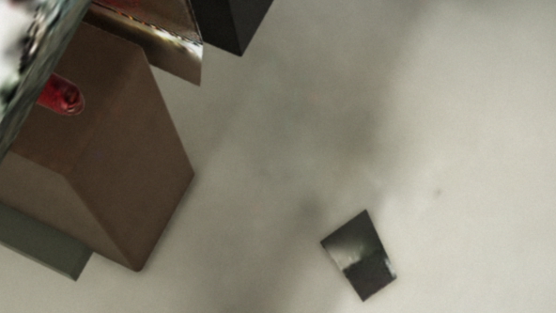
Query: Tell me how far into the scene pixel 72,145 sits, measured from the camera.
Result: 1.05 meters
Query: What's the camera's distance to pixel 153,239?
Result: 1.37 meters
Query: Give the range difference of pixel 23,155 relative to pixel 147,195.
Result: -0.23 meters
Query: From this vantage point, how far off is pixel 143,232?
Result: 1.32 meters
